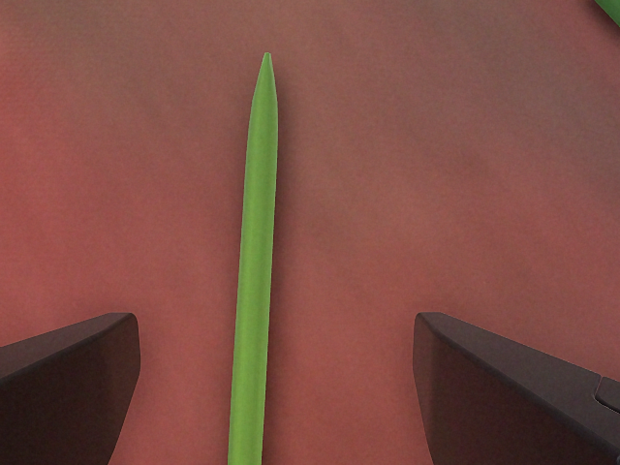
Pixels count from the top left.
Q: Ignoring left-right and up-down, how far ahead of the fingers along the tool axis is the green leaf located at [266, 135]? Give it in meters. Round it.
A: 0.04
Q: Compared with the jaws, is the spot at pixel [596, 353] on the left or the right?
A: right
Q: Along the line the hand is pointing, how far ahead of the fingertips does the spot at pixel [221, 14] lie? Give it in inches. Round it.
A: 2
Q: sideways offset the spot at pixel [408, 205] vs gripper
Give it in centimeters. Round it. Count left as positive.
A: -3
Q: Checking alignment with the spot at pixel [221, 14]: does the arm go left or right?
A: left
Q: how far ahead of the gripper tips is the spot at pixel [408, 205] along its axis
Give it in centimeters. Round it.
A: 3
